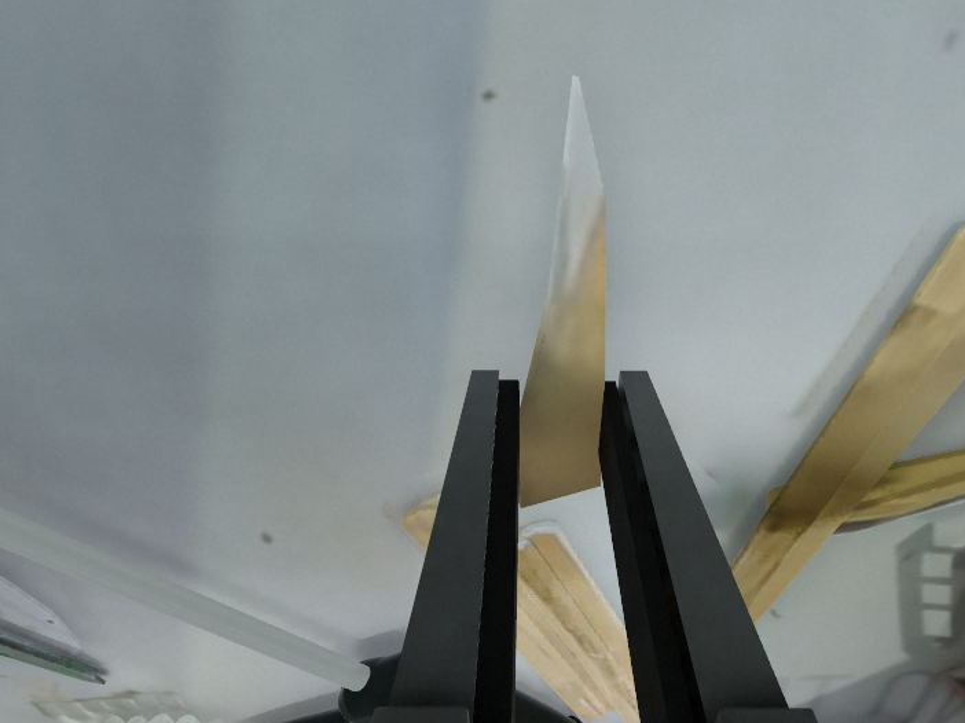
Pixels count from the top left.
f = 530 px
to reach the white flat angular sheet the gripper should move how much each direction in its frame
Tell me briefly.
15.4 cm left, 10.5 cm down and 2.9 cm forward to get there.
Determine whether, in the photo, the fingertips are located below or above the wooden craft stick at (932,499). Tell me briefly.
The fingertips appear above the wooden craft stick at (932,499) in the photo.
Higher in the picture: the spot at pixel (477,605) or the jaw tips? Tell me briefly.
In the picture, the jaw tips appear higher than the spot at pixel (477,605).
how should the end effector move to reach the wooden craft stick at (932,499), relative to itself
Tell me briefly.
9.7 cm right, 5.3 cm down and 2.8 cm forward in the hand's frame.
